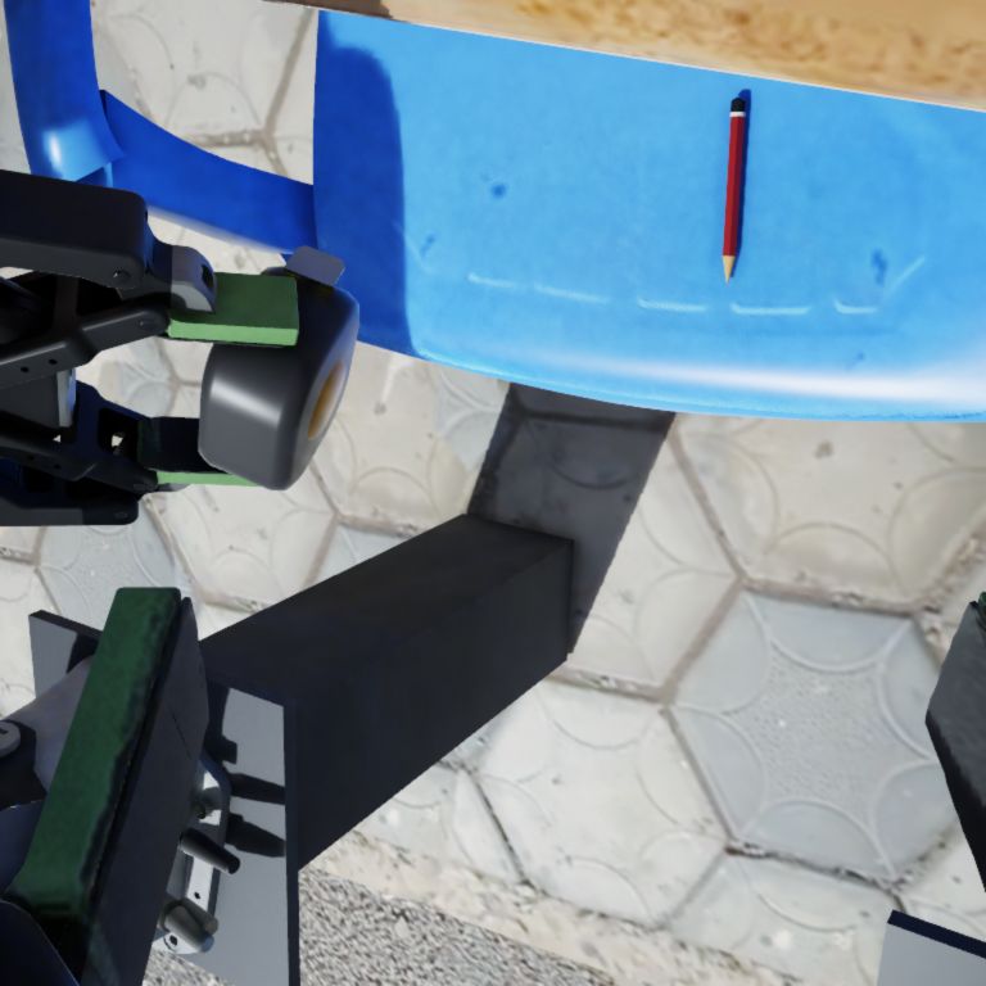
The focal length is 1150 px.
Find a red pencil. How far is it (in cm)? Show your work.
Location: (733, 198)
Edge pixels: (728, 282), (738, 97)
Apparent span = sqrt((738 - 728)^2 + (282 - 97)^2) = 185 px
Actual span: about 9.1 cm
Depth = focal length * actual span / apparent span = 1150 * 9.1 / 185 = 56.6 cm
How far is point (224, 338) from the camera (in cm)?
34.7
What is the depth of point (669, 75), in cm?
60.3
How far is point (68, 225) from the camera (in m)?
0.31
